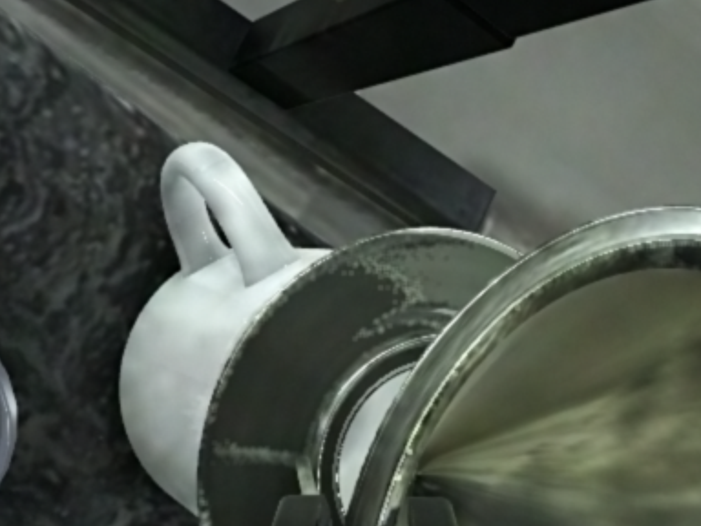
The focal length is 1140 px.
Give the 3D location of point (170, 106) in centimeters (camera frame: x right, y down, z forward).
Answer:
(-19.1, -16.6, 121.9)

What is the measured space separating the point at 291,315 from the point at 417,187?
1.057 meters

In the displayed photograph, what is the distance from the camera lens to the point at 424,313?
237 mm

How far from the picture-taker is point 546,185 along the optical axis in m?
1.428

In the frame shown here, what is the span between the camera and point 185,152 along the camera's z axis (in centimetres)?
26.2

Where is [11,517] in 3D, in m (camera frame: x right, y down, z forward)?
(-0.091, 0.068, 0.307)

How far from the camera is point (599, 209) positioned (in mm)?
1464

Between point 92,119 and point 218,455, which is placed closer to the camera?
point 218,455

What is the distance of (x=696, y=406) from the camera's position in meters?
0.200

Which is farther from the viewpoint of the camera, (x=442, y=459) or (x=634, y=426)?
(x=442, y=459)

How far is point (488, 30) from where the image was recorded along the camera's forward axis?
31.95 inches

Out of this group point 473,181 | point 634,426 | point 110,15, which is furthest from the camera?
point 473,181

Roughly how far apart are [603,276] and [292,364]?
82mm

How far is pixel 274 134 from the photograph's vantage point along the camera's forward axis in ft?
4.007

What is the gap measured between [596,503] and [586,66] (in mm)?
1291

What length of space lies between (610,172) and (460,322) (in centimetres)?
136.6

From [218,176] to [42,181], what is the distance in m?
0.076

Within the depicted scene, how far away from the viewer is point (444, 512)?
16.5cm

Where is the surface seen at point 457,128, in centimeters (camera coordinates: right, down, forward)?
(12.8, -16.1, 137.0)

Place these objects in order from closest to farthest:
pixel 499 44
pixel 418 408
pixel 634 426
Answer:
pixel 418 408, pixel 634 426, pixel 499 44

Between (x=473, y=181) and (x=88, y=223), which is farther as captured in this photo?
(x=473, y=181)

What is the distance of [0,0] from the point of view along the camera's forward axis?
1.142 meters

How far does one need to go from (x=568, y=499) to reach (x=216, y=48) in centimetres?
100.1
